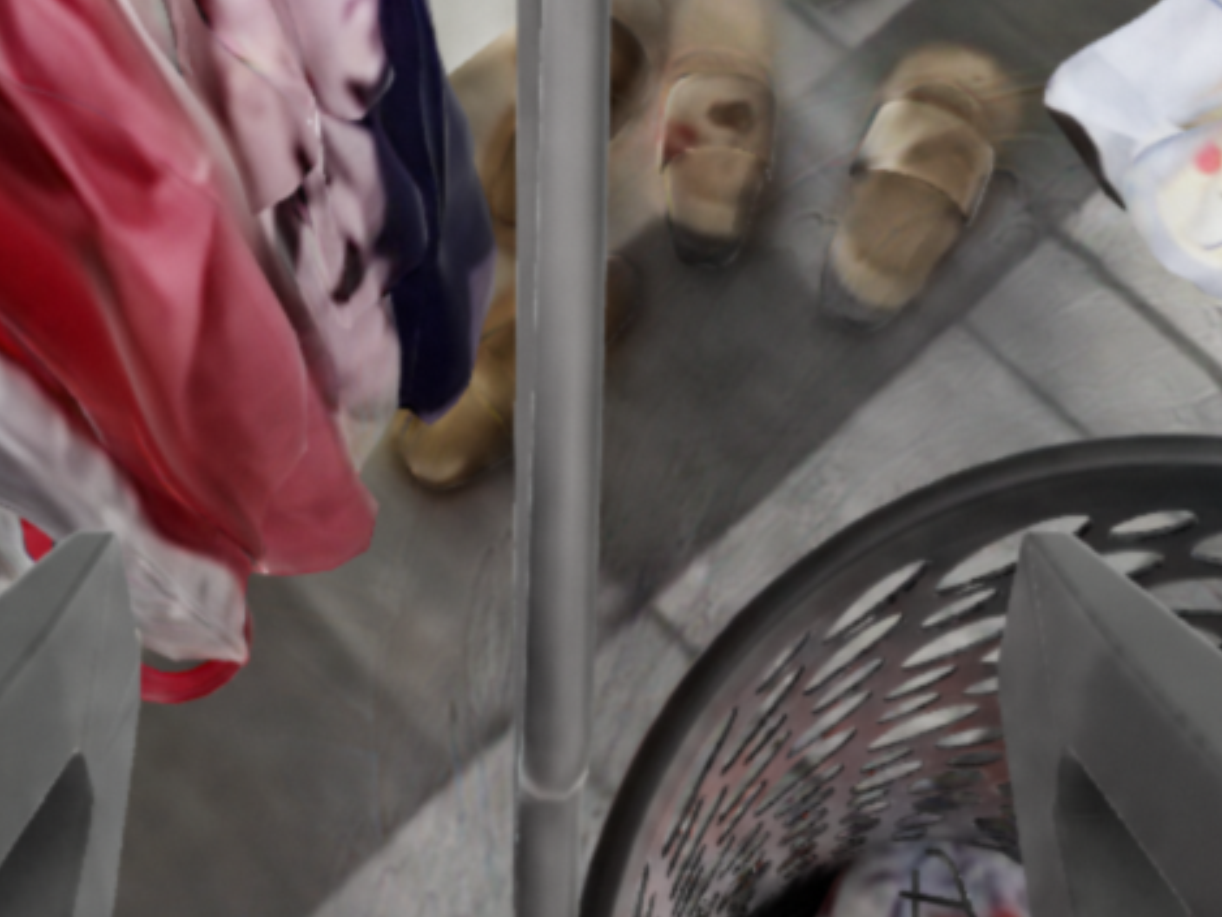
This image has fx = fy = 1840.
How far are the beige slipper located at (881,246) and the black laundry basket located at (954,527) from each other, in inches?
25.9 in

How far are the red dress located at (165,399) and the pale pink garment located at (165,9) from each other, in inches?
5.6 in

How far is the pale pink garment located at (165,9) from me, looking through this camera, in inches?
19.7 in

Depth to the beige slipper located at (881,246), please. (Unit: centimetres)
128.8 cm

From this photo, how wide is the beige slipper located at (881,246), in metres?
0.083 m

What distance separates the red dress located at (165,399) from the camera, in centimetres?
58.7 cm

